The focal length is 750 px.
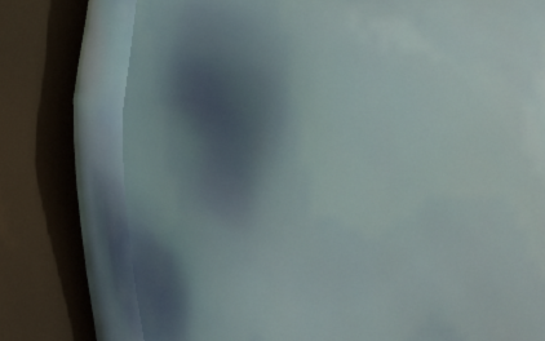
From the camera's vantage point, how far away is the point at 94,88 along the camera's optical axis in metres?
0.094

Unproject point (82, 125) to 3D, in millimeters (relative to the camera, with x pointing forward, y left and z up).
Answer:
(94, 24, 6)

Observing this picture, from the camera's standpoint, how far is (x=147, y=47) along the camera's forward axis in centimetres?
9.5

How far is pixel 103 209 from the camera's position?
9.4cm

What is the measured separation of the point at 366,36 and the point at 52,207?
0.049 meters

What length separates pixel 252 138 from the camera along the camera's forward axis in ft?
0.321

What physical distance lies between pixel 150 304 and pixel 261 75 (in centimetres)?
3.3

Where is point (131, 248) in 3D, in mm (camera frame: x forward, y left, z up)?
(95, 18, -10)

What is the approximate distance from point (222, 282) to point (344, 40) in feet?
0.119

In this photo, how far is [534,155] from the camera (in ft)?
0.366

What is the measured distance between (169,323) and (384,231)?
0.103 feet

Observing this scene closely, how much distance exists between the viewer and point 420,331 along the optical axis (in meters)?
0.104

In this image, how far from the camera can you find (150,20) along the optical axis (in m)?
0.095

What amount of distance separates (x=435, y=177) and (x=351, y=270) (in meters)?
0.018

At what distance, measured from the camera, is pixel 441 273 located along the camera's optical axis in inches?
4.14

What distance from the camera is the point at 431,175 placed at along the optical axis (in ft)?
0.348

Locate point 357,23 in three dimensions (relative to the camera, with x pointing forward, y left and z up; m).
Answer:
(0.103, -0.012, 0.020)

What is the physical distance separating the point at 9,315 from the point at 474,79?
7.3cm
